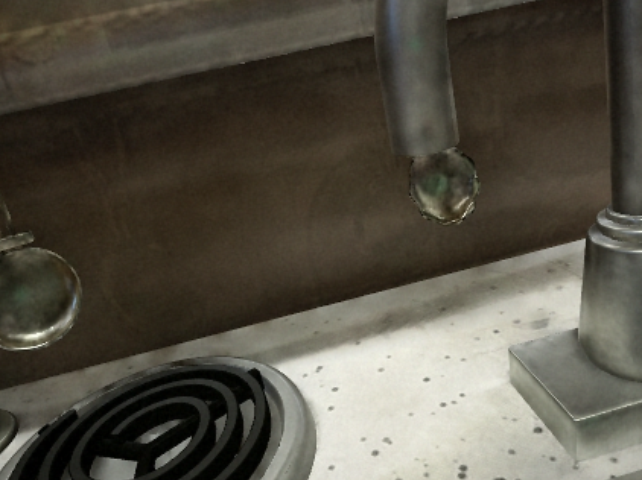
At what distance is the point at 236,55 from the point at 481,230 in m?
0.17

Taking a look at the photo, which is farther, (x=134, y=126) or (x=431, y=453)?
(x=134, y=126)

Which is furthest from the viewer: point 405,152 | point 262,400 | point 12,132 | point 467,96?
point 467,96

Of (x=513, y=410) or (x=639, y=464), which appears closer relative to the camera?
(x=639, y=464)

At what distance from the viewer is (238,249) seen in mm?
318

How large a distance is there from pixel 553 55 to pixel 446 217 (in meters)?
0.12

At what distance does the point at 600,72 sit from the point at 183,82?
0.757 feet

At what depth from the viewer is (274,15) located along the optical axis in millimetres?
257

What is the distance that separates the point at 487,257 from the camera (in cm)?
34.3

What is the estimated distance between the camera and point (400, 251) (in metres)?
0.33

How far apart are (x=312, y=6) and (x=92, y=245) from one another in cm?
16.9

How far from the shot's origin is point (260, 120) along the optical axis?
296 mm

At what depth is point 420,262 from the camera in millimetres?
337

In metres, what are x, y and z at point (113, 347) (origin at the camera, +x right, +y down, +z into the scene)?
(-0.119, 0.061, 0.326)

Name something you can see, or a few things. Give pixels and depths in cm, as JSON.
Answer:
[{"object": "hanging utensil", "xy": [3, 293], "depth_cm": 24.8}]

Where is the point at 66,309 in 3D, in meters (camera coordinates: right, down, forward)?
(-0.112, 0.030, 0.252)

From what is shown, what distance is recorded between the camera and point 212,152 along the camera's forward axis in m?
0.30

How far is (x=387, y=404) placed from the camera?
0.795 feet
